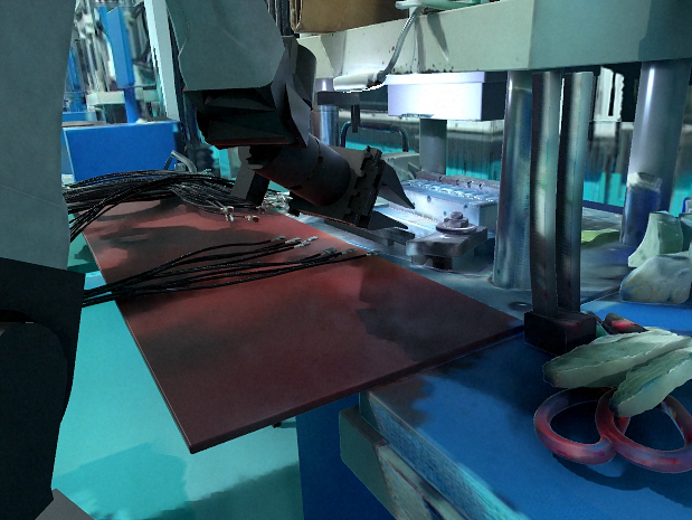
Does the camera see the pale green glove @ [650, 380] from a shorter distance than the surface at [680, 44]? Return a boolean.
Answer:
true
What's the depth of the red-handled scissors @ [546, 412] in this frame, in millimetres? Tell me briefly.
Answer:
293 mm from the camera.
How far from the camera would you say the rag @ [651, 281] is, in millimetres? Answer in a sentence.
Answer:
It's roughly 450 mm from the lens.
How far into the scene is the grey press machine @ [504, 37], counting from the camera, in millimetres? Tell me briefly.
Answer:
Maybe 408 mm.
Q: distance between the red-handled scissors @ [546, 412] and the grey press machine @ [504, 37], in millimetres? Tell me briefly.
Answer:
Roughly 276 mm.
